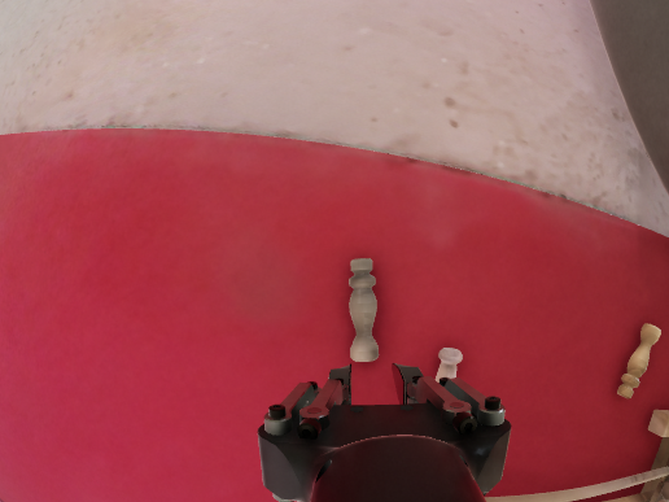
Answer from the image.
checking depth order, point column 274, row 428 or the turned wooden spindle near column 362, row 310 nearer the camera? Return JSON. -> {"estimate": "point column 274, row 428"}
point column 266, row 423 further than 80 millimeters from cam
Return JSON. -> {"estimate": true}
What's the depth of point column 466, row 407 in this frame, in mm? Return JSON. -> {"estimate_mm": 110}
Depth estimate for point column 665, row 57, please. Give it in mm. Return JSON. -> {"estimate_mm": 155}
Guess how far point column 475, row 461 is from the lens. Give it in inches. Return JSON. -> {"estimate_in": 3.6}
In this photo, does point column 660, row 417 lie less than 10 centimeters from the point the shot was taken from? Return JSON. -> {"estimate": false}
